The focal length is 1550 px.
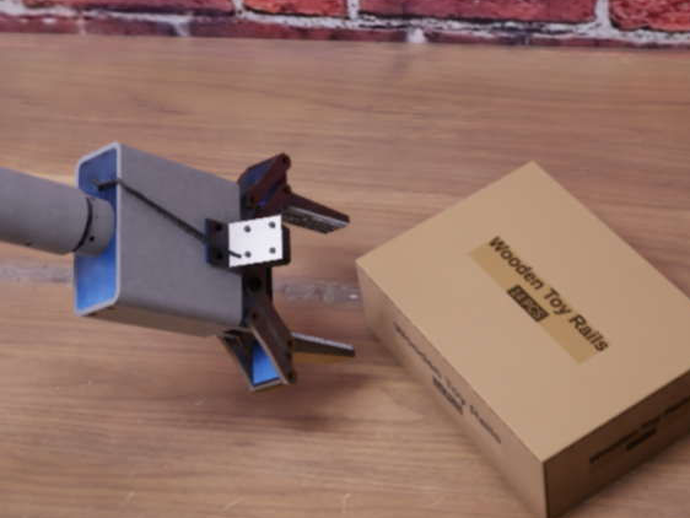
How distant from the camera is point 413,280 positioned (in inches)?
39.38

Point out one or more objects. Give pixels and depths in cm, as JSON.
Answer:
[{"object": "brown cardboard box", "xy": [505, 278], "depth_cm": 99.1}]

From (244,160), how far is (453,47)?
7.84 inches

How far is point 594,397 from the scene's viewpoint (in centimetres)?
91.8

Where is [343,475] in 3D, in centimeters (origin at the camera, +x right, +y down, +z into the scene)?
(-0.1, 13.8, 98.9)

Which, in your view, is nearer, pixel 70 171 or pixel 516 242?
pixel 516 242

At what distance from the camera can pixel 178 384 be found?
105.8 cm

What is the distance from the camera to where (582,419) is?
90.9 centimetres

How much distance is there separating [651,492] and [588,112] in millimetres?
347

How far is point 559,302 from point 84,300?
0.971 ft

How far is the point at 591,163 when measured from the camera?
114.7cm

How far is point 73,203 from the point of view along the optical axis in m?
0.86

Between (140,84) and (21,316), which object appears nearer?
(21,316)

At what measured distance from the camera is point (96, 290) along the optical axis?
878 mm

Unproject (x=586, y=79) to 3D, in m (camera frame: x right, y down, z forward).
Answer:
(0.188, -0.140, 1.211)

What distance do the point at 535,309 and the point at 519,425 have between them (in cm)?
8.9

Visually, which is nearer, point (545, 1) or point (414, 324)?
point (414, 324)

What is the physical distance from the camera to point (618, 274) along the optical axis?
0.98 m
